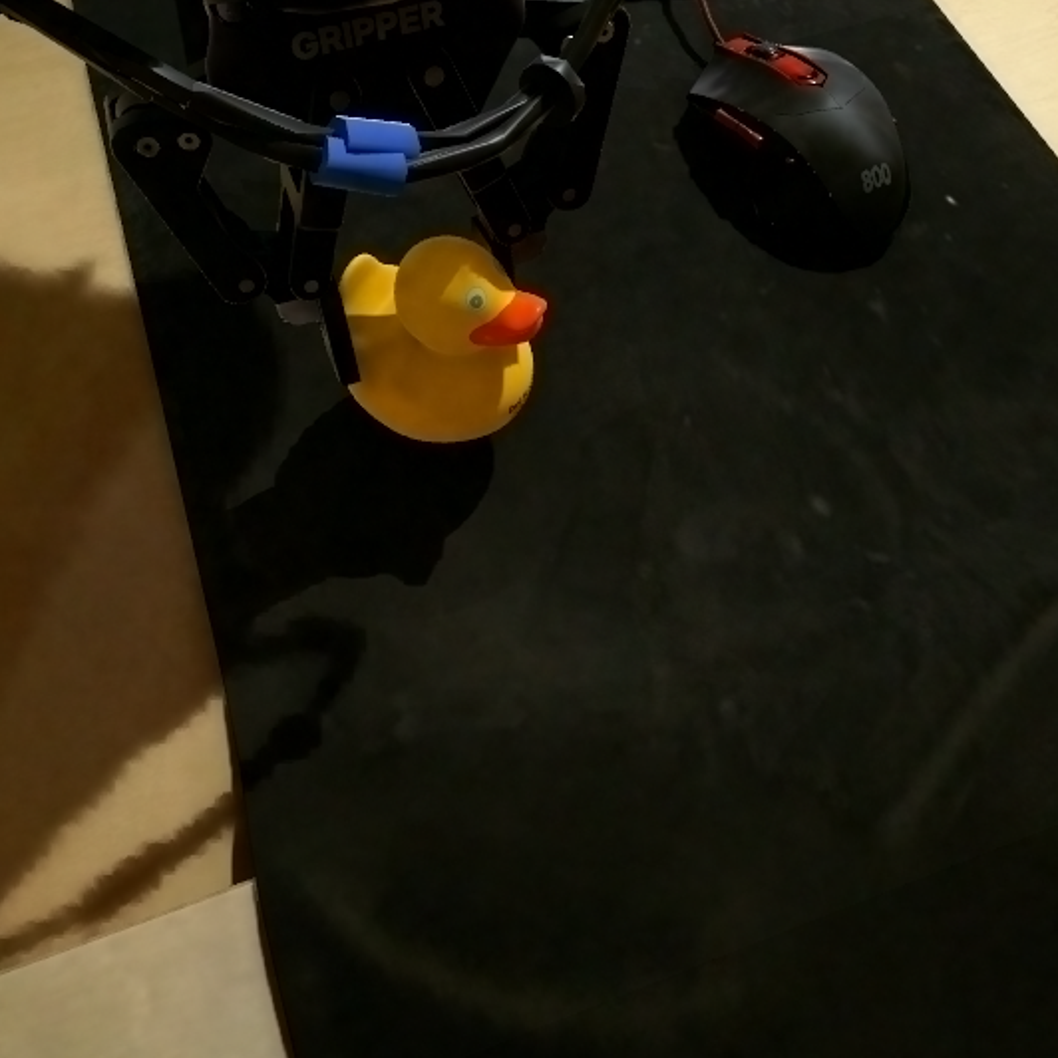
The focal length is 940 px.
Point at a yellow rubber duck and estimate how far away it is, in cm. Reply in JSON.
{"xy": [426, 309], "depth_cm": 28.6}
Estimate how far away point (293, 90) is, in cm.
23.7
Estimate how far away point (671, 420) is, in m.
0.362
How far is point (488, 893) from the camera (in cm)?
27.4
